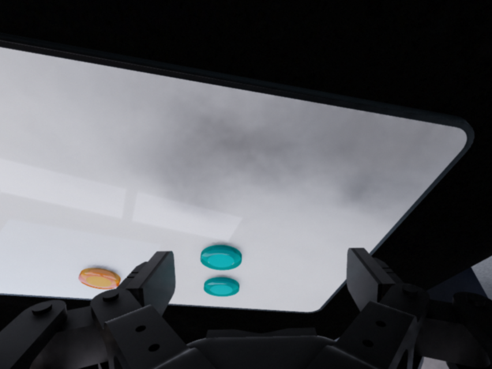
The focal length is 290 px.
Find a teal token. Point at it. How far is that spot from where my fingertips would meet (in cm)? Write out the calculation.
Where the fingertips would meet: pixel (261, 262), depth ≈ 15.0 cm
Teal token: pixel (226, 283), depth ≈ 22.7 cm
Forward = object depth - fingertip depth = 22.7 - 15.0 = 7.7 cm
Right of the fingertips ≈ -2.8 cm
Down from the fingertips ≈ 3.8 cm
Total distance = sqrt(forward^2 + right^2 + down^2) = sqrt(7.7^2 + (-2.8)^2 + 3.8^2) = 9.0 cm
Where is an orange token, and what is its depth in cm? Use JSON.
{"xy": [93, 273], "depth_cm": 21.1}
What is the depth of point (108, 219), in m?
0.176
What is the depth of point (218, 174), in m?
0.150
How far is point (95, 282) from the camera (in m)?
0.220
